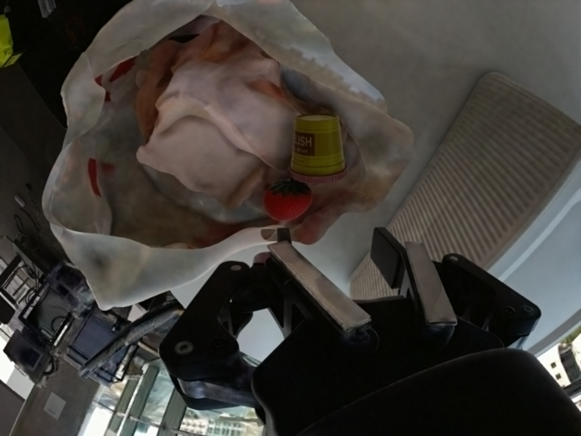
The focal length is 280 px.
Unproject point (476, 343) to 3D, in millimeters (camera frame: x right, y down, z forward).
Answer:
(60, 41, 69)

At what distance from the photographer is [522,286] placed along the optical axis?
0.606 ft

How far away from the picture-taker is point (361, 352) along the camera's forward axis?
2.55 inches

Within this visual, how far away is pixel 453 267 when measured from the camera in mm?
114

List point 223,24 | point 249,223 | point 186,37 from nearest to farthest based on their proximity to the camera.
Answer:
1. point 223,24
2. point 186,37
3. point 249,223

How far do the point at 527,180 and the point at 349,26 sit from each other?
21.0cm

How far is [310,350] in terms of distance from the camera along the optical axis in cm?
7.3

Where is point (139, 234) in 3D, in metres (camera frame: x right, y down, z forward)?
(-0.200, 0.021, 0.329)

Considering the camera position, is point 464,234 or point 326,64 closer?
point 326,64

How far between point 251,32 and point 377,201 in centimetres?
16.8

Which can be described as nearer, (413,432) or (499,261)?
(413,432)

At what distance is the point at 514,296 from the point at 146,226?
1.274 ft

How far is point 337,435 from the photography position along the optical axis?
3.5 centimetres

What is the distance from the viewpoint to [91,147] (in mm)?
268

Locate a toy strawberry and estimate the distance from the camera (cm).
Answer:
(285, 200), 23.8 cm

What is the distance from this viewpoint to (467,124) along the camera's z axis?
235mm

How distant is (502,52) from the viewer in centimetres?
19.6

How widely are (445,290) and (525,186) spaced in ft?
0.377
